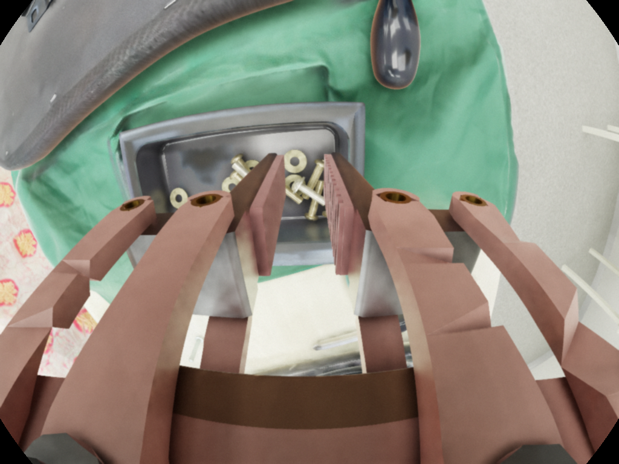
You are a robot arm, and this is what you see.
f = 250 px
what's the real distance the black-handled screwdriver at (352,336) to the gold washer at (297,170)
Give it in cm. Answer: Roughly 18.5 cm.
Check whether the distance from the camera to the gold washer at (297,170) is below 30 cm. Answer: Yes.
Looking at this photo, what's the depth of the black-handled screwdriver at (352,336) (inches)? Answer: Roughly 10.0 in.
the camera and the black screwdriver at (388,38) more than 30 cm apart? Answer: No.
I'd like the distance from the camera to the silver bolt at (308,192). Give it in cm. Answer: Roughly 17.6 cm.
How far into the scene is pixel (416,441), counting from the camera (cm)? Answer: Roughly 1.3 cm.
